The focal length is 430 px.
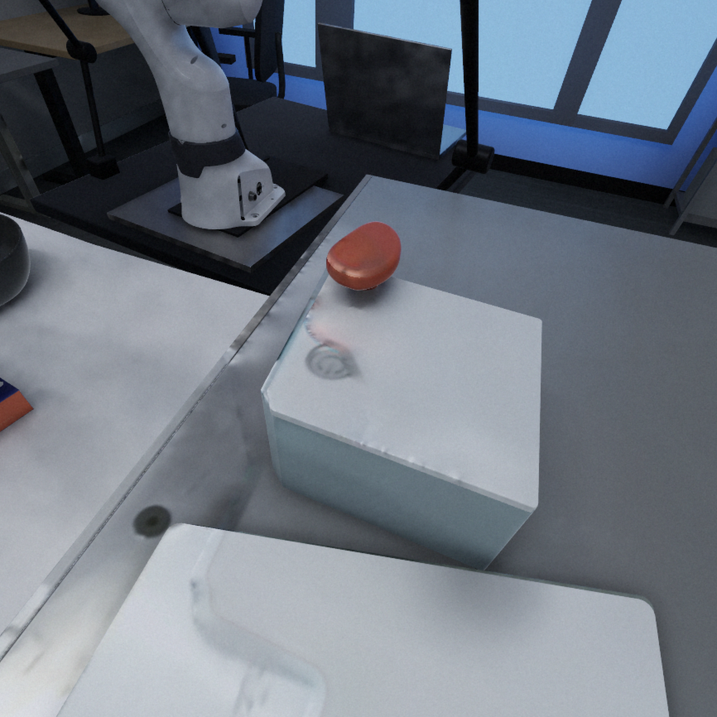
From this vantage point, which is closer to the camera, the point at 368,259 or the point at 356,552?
the point at 356,552

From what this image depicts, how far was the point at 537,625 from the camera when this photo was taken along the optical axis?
153 mm

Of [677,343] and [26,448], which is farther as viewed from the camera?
[26,448]

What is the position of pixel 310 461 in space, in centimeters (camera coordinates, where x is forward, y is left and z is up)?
(18.0, 2.0, -4.5)

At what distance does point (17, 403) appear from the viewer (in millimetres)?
453

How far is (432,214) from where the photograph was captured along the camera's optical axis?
0.43 meters

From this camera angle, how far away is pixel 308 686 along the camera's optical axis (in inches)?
5.22

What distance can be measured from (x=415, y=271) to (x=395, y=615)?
0.26 meters

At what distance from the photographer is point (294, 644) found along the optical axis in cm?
14.2

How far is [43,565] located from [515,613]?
39.7cm

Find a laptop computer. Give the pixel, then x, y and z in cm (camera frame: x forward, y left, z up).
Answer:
(392, 74), at (112.9, -7.7, 64.5)

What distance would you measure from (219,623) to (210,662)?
1.3cm

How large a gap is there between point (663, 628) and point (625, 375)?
15.9cm

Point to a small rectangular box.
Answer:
(399, 382)

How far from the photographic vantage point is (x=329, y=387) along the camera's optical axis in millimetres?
174

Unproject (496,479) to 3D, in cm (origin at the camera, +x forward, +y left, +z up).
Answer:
(14.8, -4.8, -4.4)

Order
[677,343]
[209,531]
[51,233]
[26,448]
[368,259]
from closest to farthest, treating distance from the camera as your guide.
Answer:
[209,531] → [368,259] → [677,343] → [26,448] → [51,233]

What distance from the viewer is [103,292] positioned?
0.63 m

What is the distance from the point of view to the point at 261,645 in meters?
0.14
